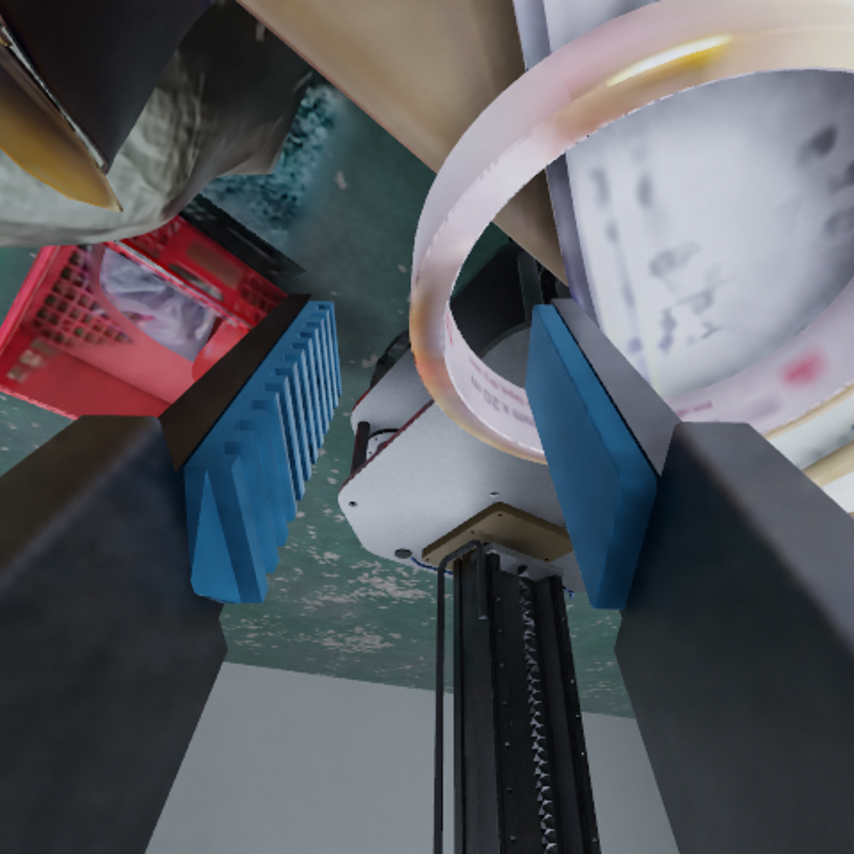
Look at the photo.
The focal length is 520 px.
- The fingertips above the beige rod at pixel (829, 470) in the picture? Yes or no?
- yes
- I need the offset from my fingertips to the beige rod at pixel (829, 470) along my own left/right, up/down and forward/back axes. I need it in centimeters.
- right 10.9 cm / down 5.1 cm / forward 3.5 cm
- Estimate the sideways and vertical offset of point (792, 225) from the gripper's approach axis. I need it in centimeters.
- right 6.3 cm / up 1.7 cm
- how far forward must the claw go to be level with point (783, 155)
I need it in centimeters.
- 0.8 cm
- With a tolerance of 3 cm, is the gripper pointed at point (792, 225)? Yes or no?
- no
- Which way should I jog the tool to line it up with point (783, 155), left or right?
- right
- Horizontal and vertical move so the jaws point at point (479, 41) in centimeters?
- right 0.8 cm / up 4.3 cm
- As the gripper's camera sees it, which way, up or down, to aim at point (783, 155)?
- up
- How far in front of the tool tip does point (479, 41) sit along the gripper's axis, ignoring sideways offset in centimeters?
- 1.5 cm
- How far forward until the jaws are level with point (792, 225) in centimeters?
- 1.3 cm
